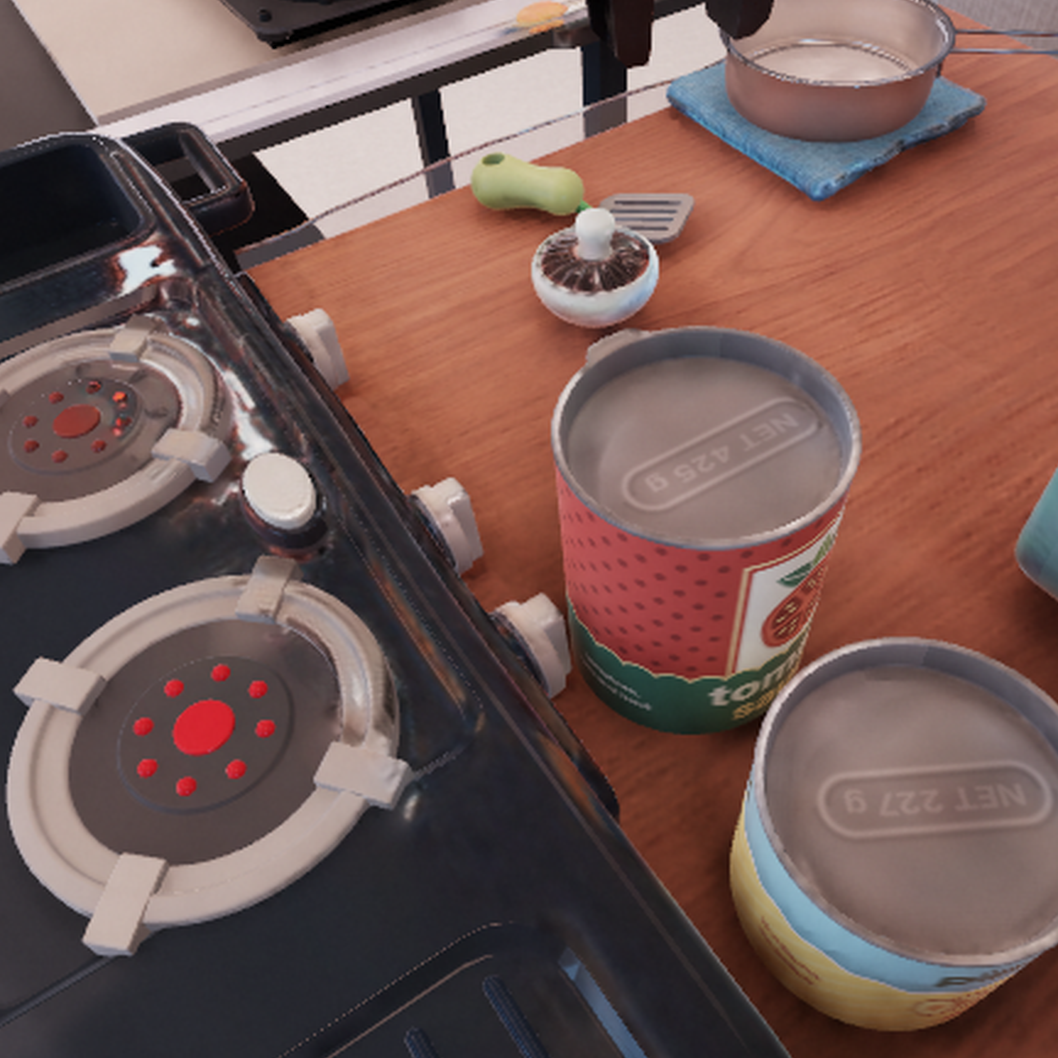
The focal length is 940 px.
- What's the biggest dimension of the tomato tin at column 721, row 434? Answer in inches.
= 4
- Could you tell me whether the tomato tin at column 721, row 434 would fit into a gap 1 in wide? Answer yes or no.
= No
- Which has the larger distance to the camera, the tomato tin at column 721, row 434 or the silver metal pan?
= silver metal pan
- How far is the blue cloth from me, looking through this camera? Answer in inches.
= 16
